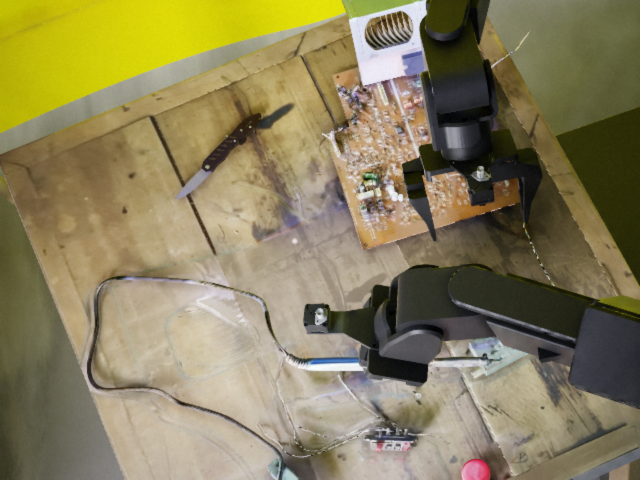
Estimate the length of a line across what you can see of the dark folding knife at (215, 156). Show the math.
Real size ≈ 13.1 cm
Edges: (182, 188), (260, 115)
Size in pixels = √((260 - 182)² + (188 - 115)²) = 107 px
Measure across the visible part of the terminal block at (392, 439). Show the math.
Real size ≈ 5.9 cm
Edges: (364, 439), (417, 439)
Size in pixels = 417 - 364 = 53 px
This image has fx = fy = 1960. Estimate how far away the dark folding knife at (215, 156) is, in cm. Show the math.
Depth = focal length × real size / size in pixels = 1960 × 13.1 / 107 = 240.0 cm
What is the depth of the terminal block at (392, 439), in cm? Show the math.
Depth = focal length × real size / size in pixels = 1960 × 5.9 / 53 = 218.2 cm
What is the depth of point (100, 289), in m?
2.271
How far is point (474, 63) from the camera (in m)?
2.068
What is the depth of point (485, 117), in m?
2.083
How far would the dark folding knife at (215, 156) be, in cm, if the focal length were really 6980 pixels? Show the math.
Depth = focal length × real size / size in pixels = 6980 × 13.1 / 107 = 854.6 cm
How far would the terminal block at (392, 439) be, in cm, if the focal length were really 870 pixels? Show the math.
Depth = focal length × real size / size in pixels = 870 × 5.9 / 53 = 96.8 cm
